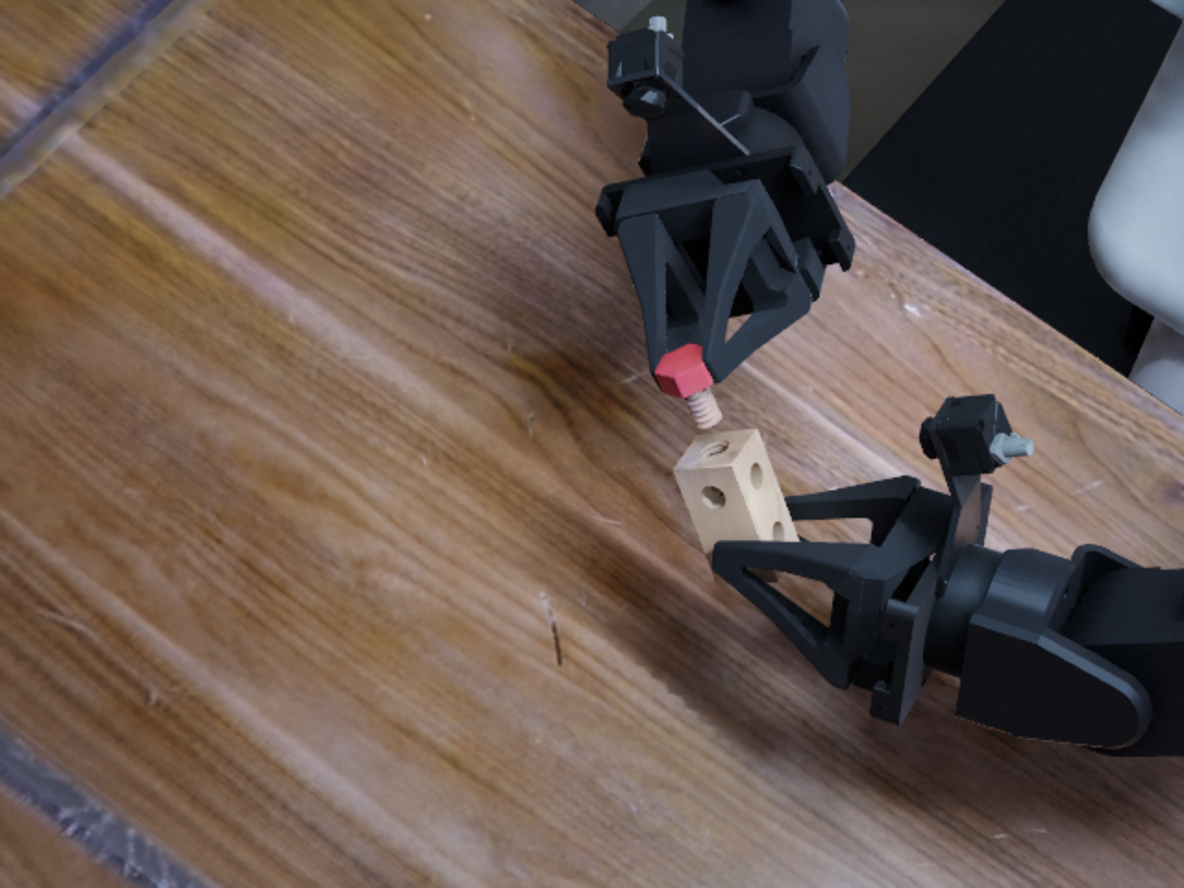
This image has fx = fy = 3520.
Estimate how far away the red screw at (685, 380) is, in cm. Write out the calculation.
Actual size: about 3.7 cm
Endpoints: (674, 349), (702, 428)
Apparent size = sqrt((702 - 674)^2 + (428 - 349)^2) = 84 px
Distance from the camera = focal length * actual size / apparent size = 3520 * 3.7 / 84 = 155.0 cm
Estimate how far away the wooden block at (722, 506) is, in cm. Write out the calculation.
Actual size: about 4.1 cm
Endpoints: (692, 518), (778, 485)
Apparent size = sqrt((778 - 692)^2 + (518 - 485)^2) = 92 px
Distance from the camera = focal length * actual size / apparent size = 3520 * 4.1 / 92 = 156.9 cm
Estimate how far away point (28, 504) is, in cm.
166.0
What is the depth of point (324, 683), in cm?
161.4
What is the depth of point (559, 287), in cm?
170.8
